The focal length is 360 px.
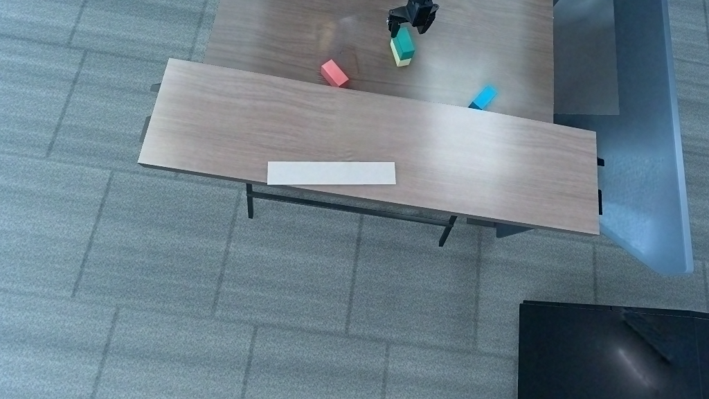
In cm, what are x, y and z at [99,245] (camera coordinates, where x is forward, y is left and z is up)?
(134.8, 95.7, -17.3)

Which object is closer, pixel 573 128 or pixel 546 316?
pixel 573 128

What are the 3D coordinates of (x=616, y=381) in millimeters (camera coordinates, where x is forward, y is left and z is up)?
(933, -681, -472)

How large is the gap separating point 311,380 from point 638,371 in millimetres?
980

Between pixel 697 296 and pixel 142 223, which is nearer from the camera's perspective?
pixel 142 223

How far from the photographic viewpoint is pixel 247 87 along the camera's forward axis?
2.083 ft

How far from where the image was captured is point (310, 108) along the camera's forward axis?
25.07 inches

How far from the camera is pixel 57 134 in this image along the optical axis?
4.697 feet

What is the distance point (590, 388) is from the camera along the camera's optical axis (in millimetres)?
1015

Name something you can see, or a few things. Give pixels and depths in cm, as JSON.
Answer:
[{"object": "red block", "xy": [330, 71], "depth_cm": 76.9}, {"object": "green block", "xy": [408, 49], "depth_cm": 76.7}, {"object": "blue block", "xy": [487, 96], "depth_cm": 79.1}]

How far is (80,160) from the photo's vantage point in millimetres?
1416

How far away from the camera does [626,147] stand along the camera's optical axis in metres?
0.858

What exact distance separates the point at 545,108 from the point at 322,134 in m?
0.544

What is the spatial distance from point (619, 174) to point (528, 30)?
41.2 centimetres

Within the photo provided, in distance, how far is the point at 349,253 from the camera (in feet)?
4.678

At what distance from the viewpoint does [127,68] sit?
1526mm

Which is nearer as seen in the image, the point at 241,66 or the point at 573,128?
the point at 573,128

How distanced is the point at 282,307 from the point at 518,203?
3.280 ft
